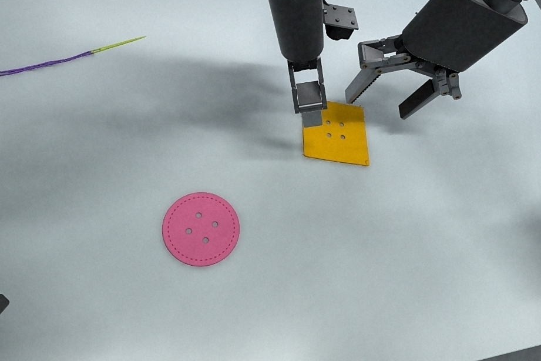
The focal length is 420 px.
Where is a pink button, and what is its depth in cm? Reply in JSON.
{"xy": [180, 215], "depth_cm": 44.7}
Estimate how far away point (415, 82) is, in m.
0.68
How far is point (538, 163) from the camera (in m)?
0.67
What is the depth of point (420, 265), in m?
0.51
